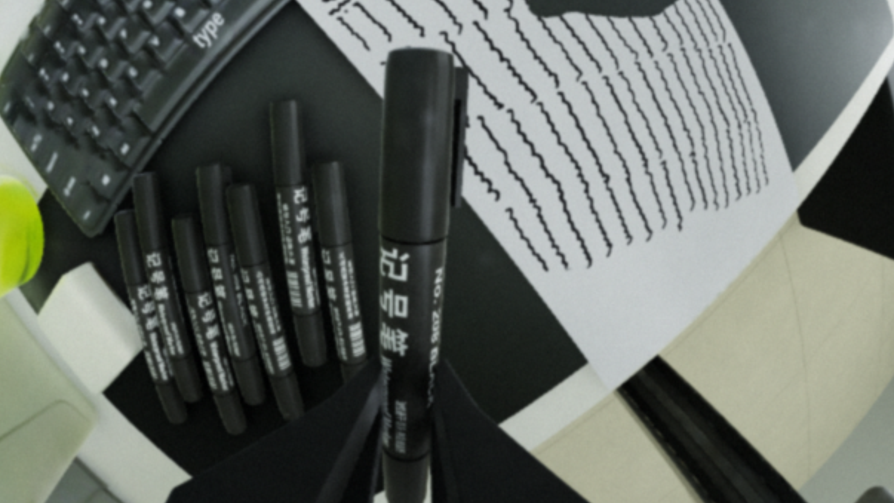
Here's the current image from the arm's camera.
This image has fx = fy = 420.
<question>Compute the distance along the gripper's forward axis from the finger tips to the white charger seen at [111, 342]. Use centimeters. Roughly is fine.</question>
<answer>5 cm</answer>
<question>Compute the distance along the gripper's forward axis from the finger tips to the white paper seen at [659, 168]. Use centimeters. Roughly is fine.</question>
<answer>12 cm</answer>
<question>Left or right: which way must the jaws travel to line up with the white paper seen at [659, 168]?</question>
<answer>Right</answer>
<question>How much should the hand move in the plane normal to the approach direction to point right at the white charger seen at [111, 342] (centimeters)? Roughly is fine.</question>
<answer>18 cm to the left and 4 cm down</answer>
